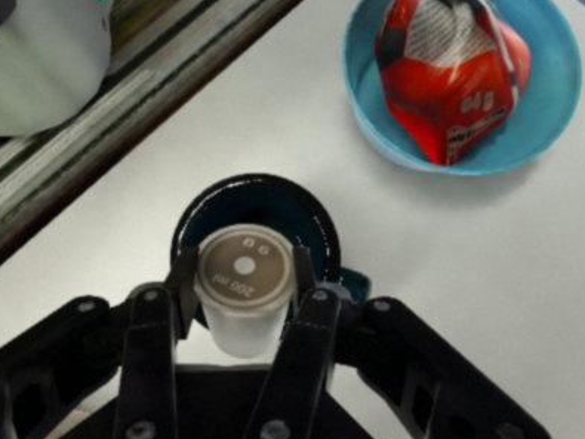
* **lens-to-red snack bag at [455, 36] distance (cm):** 26.8
* **the small white cup at [243, 254] to the red snack bag at [455, 36] straight line (cm):** 21.3
* **Euclidean distance pixel [160, 410] to pixel [179, 131] (cm):** 30.3
* **pixel [529, 70] z-depth (cm):** 31.1
* **pixel [179, 131] distance to camera (cm):** 34.8
